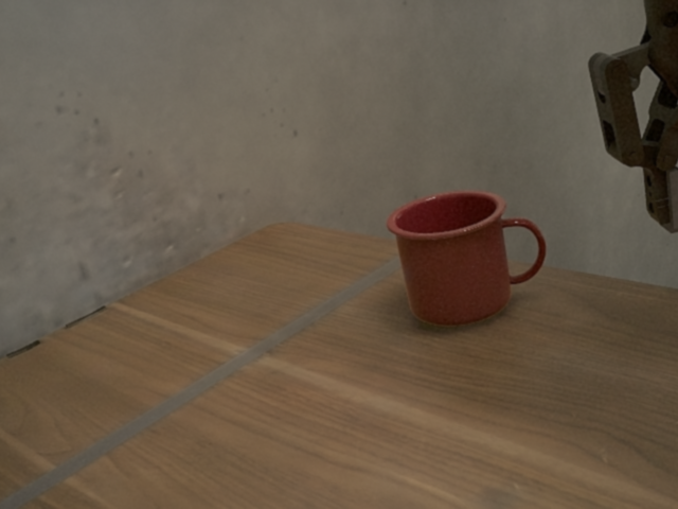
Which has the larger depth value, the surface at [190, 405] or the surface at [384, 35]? surface at [384, 35]
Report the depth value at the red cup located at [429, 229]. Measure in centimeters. 71.6
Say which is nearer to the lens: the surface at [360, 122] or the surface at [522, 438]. surface at [522, 438]
